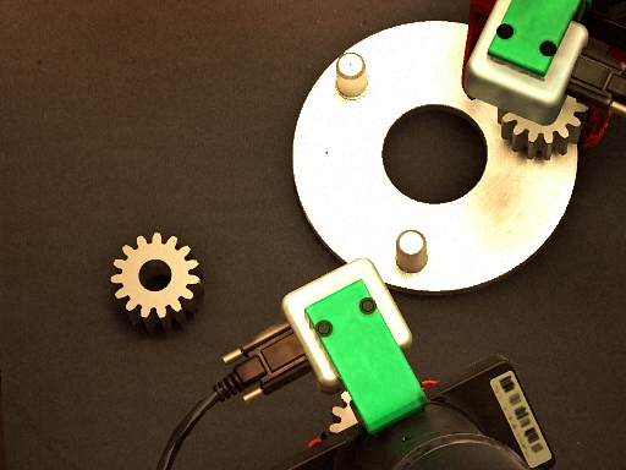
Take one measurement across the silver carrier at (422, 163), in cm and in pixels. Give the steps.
True size ~ 13.3 cm
Edge pixels: (331, 63), (518, 269)
Size in the image = sqrt((518 - 331)**2 + (269 - 63)**2) = 278 px
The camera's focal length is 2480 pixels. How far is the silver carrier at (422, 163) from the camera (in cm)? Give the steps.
Distance from the camera = focal length * true size / size in the image = 2480 * 13.3 / 278 = 118.6 cm
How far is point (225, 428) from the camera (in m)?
1.169
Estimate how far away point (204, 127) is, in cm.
121.4
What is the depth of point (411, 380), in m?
0.976
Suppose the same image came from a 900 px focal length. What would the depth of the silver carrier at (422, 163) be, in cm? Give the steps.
Distance from the camera = focal length * true size / size in the image = 900 * 13.3 / 278 = 43.1 cm
